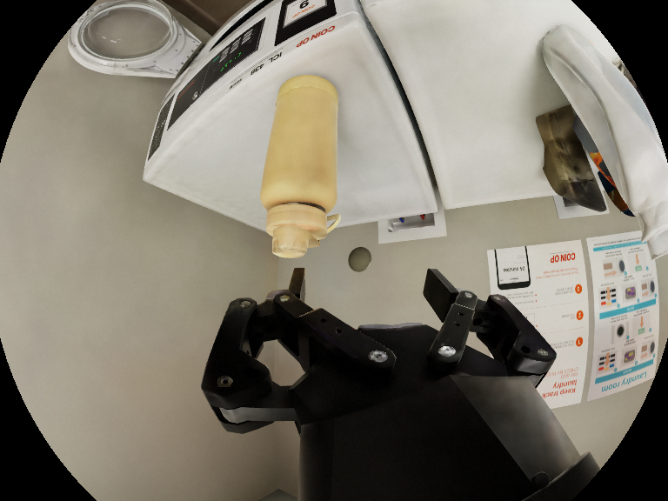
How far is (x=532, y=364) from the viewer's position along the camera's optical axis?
65mm

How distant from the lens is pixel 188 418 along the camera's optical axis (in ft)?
2.035

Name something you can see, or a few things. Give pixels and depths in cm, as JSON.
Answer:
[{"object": "yellow water bottle", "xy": [308, 103], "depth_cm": 26.2}]

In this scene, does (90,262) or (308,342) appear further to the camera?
(90,262)

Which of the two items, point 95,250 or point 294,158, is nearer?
point 294,158

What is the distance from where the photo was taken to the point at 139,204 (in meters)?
0.604

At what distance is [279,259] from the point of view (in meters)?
1.201

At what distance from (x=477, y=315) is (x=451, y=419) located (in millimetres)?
99

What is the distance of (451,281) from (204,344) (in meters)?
0.950

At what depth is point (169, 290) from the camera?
2.242 ft

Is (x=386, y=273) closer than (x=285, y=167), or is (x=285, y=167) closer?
(x=285, y=167)

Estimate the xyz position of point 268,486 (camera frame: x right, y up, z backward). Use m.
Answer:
(-0.362, -1.300, -0.810)

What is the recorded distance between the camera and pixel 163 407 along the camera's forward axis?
552mm

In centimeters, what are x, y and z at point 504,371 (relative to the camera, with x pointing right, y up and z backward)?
(6.5, -4.6, -6.6)

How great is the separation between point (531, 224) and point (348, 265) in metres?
0.760

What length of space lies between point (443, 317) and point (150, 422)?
0.960m

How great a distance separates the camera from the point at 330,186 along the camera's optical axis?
251 mm

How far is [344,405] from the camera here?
5.9cm
